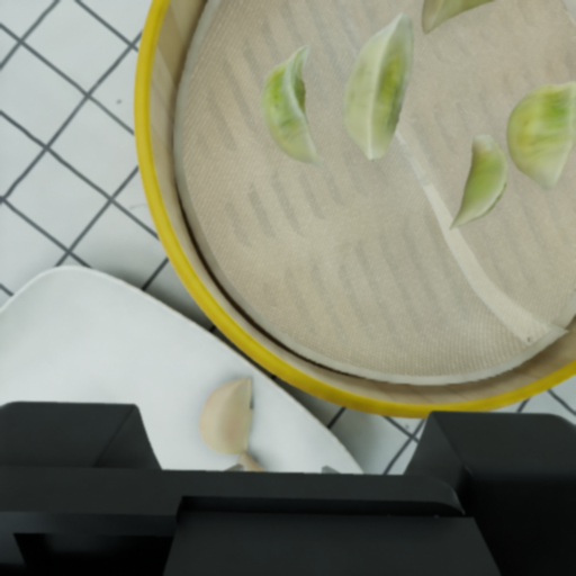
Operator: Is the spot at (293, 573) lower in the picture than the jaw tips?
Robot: Yes
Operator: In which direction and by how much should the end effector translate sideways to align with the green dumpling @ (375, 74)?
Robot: Right by 4.2 centimetres
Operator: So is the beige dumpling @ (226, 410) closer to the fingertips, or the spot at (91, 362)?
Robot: The beige dumpling @ (226, 410)
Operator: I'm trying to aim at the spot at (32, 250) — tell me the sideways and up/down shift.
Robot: Left by 14.8 centimetres, up by 6.8 centimetres
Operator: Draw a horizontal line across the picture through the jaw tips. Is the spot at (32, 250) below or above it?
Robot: Above
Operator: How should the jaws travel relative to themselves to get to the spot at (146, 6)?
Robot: Left by 8.2 centimetres, up by 20.1 centimetres, forward by 15.1 centimetres
